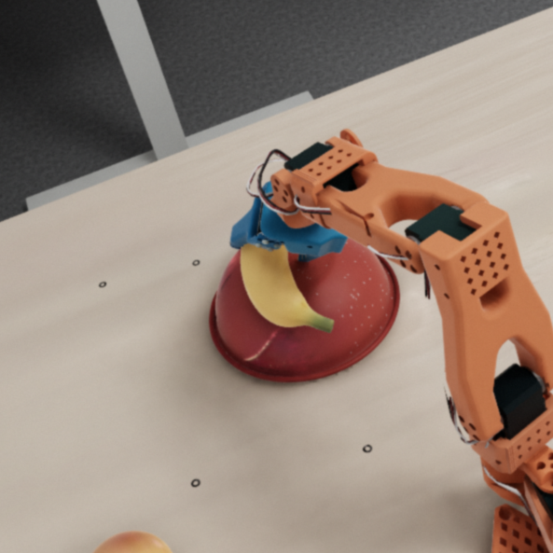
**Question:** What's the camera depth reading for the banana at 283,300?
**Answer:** It's about 31.9 inches away.

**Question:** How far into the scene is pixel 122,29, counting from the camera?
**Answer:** 79.4 inches or so.

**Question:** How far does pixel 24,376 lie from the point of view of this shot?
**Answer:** It's 36.7 inches away.

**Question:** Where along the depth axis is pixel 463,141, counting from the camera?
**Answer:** It's 40.1 inches away.

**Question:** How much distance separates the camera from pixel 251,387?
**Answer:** Approximately 34.2 inches.

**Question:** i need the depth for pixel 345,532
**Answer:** 30.0 inches.

